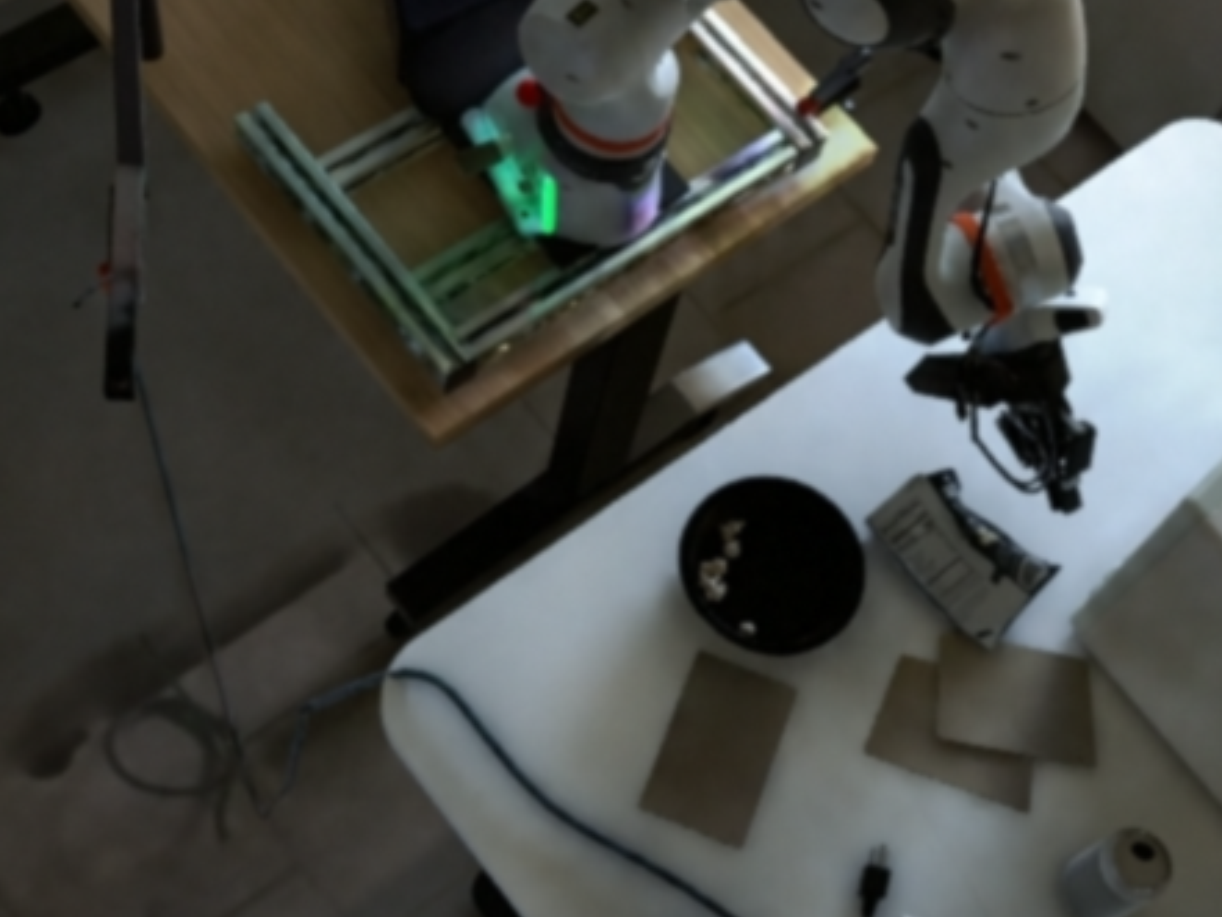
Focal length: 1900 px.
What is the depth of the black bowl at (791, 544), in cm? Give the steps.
Physical span ~ 17.8 cm
Edge pixels: (679, 566), (863, 566)
Span in the image = 863 - 679 = 184 px
Distance from the camera = focal length * physical span / span in the image = 1900 * 17.8 / 184 = 183.8 cm
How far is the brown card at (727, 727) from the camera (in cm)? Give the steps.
Physical span ~ 16.1 cm
Edge pixels: (689, 828), (749, 671)
Span in the image = sqrt((749 - 689)**2 + (828 - 671)**2) = 168 px
Distance from the camera = focal length * physical span / span in the image = 1900 * 16.1 / 168 = 182.1 cm
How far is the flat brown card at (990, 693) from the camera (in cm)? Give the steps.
Physical span ~ 15.7 cm
Edge pixels: (936, 683), (1091, 714)
Span in the image = sqrt((1091 - 936)**2 + (714 - 683)**2) = 158 px
Distance from the camera = focal length * physical span / span in the image = 1900 * 15.7 / 158 = 188.8 cm
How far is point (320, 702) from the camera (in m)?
1.784
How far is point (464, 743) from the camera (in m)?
1.725
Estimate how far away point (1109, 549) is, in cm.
192.6
